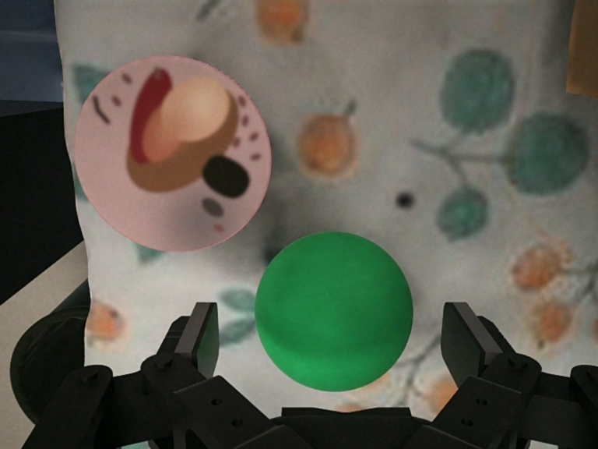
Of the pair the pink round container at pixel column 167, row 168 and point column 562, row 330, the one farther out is point column 562, row 330.
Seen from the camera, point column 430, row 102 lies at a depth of 20.5 centimetres.
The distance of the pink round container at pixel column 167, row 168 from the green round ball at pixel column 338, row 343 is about 7.8 centimetres.
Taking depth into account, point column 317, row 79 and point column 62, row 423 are 14.7 centimetres apart.
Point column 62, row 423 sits 11.6 centimetres from the camera.
